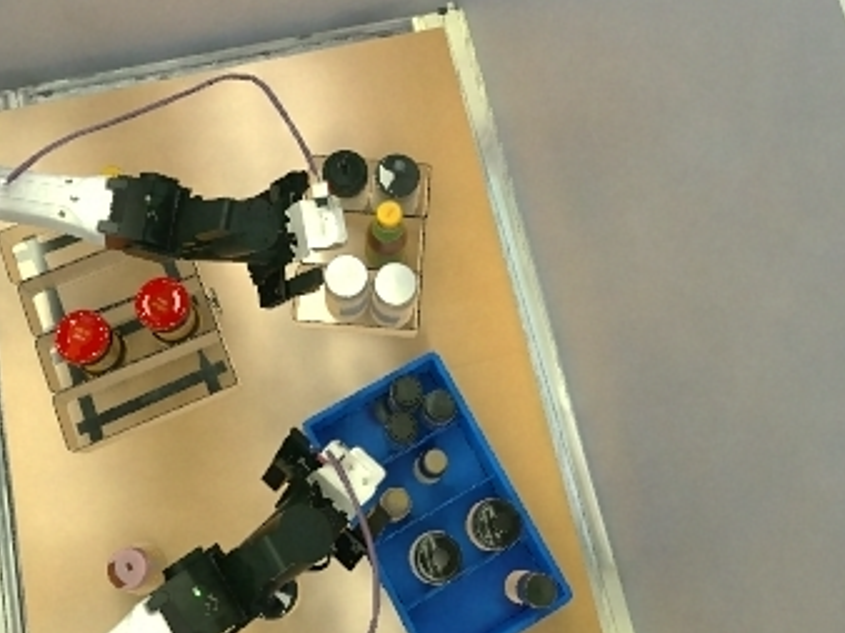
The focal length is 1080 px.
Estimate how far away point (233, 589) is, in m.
1.02
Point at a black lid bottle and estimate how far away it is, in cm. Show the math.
Position in the image: (438, 566)
Endpoints: (436, 531), (436, 585)
Span in the image = 585 - 531 = 54 px
Actual span ≈ 6.2 cm
Distance = focal length * actual span / span in the image = 1080 * 6.2 / 54 = 124.0 cm
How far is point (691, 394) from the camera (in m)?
1.01
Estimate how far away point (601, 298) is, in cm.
124.6
